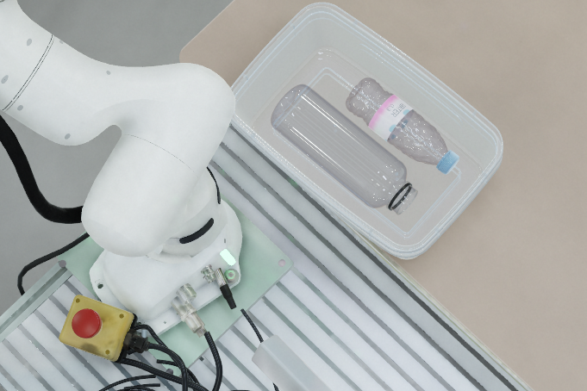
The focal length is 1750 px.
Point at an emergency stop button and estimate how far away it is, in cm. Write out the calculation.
Pixel: (106, 335)
Edges: (66, 317), (148, 346)
Span in pixels = sqrt((148 - 66)**2 + (346 - 317)**2) = 87 px
Real span ~ 11.9 cm
Depth = focal length * real span / span in pixels = 1750 * 11.9 / 87 = 239.4 cm
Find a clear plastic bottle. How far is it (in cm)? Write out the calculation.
Pixel: (301, 113)
Edges: (281, 99), (410, 204)
Span in pixels = sqrt((410 - 281)**2 + (204 - 99)**2) = 166 px
Real span ~ 21.9 cm
Depth = focal length * real span / span in pixels = 1750 * 21.9 / 166 = 230.9 cm
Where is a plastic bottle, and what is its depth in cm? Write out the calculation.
Pixel: (396, 120)
Edges: (353, 88), (442, 157)
Span in pixels = sqrt((442 - 353)**2 + (157 - 88)**2) = 113 px
Real span ~ 14.8 cm
Depth = focal length * real span / span in pixels = 1750 * 14.8 / 113 = 229.2 cm
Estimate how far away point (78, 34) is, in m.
3.416
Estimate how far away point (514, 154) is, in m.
2.351
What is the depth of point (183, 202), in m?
2.139
